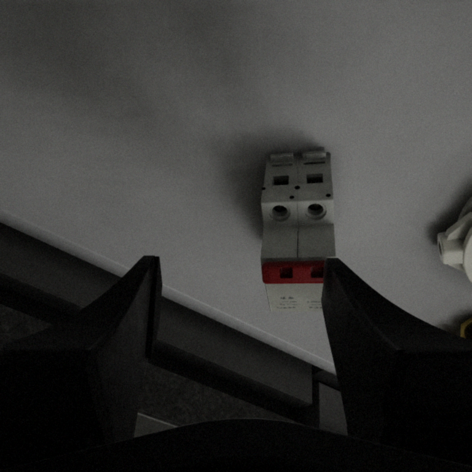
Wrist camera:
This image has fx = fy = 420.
To get the tool pointing straight at the white circuit breaker, which way do I go and by how much? I need it in inches.
Right: 1.0 inches, then up: 0.3 inches
How much more forward travel do the fingers need to be level with the white circuit breaker? I need it in inches.
1.8 inches
How far to the left or right of where the gripper is pointing is the point at (467,297)? I need it in inches.
Right: 6.2 inches
